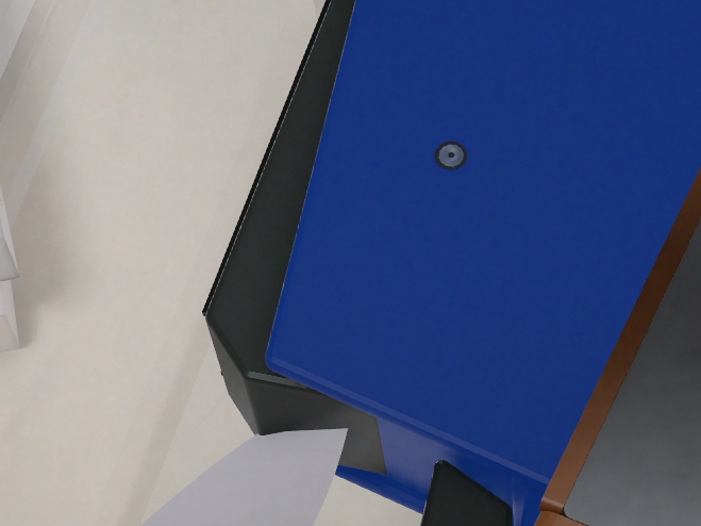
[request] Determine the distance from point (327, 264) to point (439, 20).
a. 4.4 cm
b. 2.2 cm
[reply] a. 4.4 cm
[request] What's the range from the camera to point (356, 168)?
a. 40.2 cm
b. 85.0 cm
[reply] a. 40.2 cm
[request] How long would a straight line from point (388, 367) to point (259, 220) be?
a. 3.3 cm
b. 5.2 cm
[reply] a. 3.3 cm
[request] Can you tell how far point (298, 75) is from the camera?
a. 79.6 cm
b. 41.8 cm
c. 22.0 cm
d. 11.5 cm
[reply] b. 41.8 cm
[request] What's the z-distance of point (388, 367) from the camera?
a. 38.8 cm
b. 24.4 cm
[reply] a. 38.8 cm
